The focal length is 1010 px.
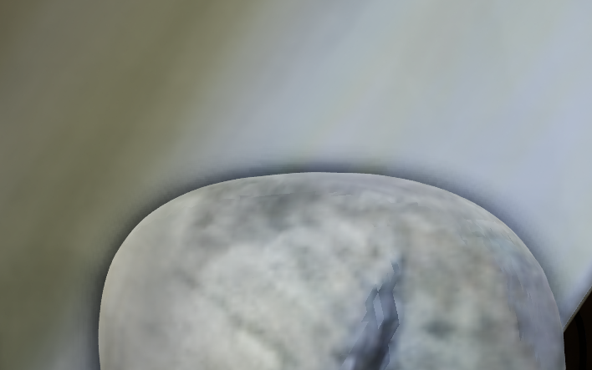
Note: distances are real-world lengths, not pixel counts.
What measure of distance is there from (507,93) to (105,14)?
4.6 cm

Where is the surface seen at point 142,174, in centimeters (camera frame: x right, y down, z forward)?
(-1.8, -0.1, 11.7)

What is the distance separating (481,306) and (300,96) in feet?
0.116

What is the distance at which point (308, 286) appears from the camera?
0.298 feet

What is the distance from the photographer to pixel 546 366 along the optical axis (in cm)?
9.3

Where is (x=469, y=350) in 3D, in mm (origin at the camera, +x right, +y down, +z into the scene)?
(16, 15, 93)

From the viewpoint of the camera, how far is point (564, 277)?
0.382ft

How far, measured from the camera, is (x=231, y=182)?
4.03 inches

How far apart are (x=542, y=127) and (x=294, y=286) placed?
0.132 ft

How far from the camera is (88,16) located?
0.116 metres

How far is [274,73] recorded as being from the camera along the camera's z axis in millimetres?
116

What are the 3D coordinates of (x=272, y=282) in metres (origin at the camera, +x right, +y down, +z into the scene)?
(-0.002, 0.009, 0.092)

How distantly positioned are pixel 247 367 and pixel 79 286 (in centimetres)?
3.6

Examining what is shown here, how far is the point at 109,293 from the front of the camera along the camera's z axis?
103 millimetres

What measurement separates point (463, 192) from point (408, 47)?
0.70 inches

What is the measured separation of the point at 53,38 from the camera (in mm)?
116

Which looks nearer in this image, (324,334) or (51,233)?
(324,334)

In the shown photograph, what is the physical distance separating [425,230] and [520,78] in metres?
0.030

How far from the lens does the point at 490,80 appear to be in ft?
0.377

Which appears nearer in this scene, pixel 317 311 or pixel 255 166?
pixel 317 311
